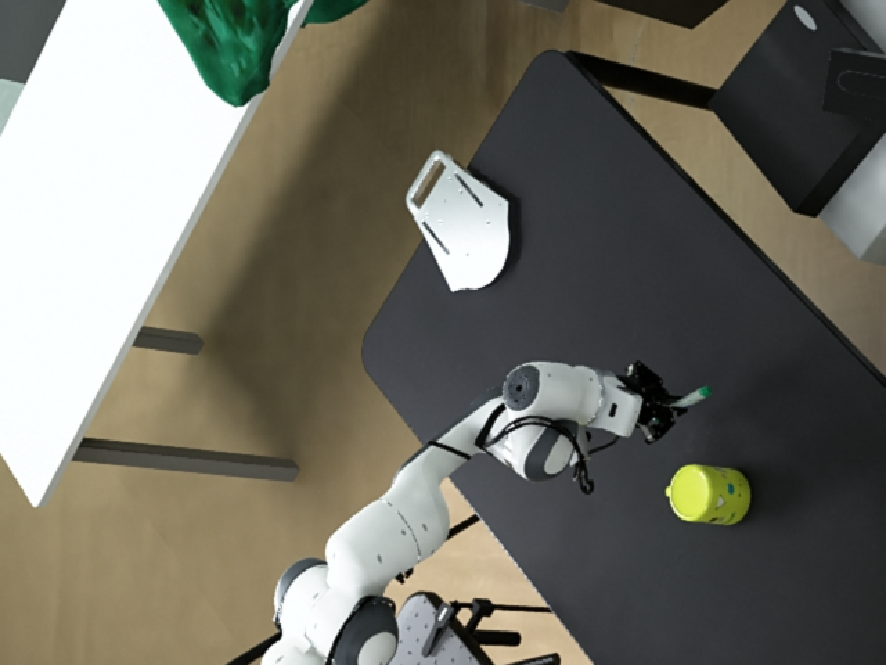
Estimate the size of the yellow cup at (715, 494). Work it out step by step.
Real span ≈ 12.9 cm
Edges: (665, 490), (750, 498)
Span in pixels = √((750 − 665)² + (498 − 490)²) = 85 px
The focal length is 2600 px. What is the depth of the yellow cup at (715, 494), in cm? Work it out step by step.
Depth = focal length × real span ÷ span in pixels = 2600 × 12.9 ÷ 85 = 394.6 cm
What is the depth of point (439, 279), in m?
4.553
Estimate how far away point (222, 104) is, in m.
5.094
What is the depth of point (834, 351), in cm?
391.9
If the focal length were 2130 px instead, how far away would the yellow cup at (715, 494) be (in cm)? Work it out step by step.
Depth = focal length × real span ÷ span in pixels = 2130 × 12.9 ÷ 85 = 323.3 cm
